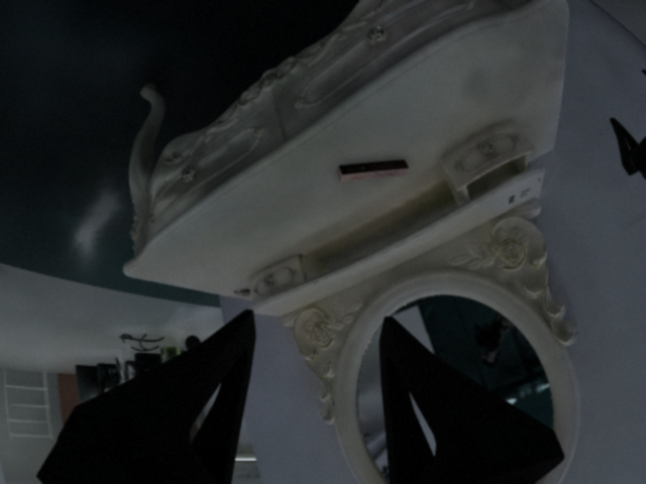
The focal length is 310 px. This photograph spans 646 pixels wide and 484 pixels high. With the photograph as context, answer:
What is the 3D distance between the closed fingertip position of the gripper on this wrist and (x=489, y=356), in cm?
63.6

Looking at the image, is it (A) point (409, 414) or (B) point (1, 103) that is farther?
(B) point (1, 103)

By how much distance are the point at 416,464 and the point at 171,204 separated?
23.59 inches

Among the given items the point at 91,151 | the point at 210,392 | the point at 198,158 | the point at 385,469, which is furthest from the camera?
the point at 91,151

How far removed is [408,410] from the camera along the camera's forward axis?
91mm

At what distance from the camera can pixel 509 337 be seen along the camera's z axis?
577 millimetres

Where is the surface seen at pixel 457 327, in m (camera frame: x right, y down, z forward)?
(0.302, 0.191, 0.644)

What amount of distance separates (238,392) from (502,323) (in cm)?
66.4

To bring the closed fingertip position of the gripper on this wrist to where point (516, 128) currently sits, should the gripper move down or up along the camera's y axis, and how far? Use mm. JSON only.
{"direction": "up", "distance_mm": 239}

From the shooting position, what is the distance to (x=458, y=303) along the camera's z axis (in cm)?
65.7

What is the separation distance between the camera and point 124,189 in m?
1.363

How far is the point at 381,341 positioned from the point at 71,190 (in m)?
1.726

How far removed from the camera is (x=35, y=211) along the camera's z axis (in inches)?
47.89

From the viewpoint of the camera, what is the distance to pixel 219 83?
1.047 m

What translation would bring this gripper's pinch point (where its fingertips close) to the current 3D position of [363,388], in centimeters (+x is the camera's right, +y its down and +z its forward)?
(10.3, 33.3, 60.3)

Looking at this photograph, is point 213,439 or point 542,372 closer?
point 213,439

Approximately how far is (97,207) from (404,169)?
63.81 inches

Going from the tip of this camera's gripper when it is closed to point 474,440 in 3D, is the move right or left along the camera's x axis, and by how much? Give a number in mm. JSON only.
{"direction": "right", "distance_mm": 28}

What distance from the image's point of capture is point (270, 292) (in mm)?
757

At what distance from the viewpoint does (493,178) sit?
1.935 feet

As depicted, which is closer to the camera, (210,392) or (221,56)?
(210,392)

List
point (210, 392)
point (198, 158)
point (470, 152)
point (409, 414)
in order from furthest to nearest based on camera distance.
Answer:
point (198, 158) > point (470, 152) > point (409, 414) > point (210, 392)

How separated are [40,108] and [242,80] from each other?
84.4cm

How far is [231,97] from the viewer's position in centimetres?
112.4

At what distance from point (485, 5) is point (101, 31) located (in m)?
1.079

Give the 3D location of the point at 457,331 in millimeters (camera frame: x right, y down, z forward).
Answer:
(302, 200, 641)

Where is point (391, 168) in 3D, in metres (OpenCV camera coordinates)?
(0.115, -0.124, 0.515)
